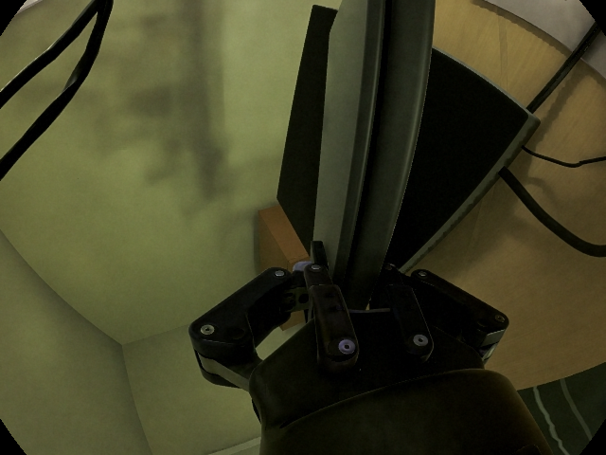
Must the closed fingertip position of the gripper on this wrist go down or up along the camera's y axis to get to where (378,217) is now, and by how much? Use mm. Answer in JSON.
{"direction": "up", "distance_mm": 23}

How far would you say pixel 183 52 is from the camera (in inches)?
29.24

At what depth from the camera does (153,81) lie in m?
0.761

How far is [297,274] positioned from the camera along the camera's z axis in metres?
0.126

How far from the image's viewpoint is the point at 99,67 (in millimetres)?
583

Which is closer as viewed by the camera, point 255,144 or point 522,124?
point 522,124

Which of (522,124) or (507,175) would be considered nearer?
(522,124)

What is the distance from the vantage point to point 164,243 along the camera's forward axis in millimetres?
1372

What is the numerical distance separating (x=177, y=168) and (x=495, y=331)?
1.299m

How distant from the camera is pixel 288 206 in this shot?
0.598m

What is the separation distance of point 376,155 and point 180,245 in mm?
1612

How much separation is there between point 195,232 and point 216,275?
0.530 metres

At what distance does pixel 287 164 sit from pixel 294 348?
1.630ft

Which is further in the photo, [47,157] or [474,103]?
[47,157]

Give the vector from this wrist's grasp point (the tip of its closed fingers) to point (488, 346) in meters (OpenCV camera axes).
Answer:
(0.053, 0.031, -0.095)

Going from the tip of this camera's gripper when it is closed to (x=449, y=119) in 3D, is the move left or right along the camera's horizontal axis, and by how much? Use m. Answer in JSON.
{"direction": "right", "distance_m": 0.113}

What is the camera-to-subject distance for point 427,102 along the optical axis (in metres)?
0.203

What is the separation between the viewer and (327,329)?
0.074 m

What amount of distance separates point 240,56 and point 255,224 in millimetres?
1087

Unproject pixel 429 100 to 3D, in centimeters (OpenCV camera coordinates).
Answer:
(12.5, -12.5, 20.0)

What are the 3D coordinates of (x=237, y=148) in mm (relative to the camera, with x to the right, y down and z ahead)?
(-344, -413, 1213)

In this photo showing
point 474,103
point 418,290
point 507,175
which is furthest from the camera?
point 507,175

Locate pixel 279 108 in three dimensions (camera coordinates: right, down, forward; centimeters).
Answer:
(-12.0, -61.2, 116.8)

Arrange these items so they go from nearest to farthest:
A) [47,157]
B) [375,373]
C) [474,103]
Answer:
[375,373], [474,103], [47,157]

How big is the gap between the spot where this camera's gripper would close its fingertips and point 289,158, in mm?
392

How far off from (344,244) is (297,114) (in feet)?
1.316

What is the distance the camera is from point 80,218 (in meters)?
0.936
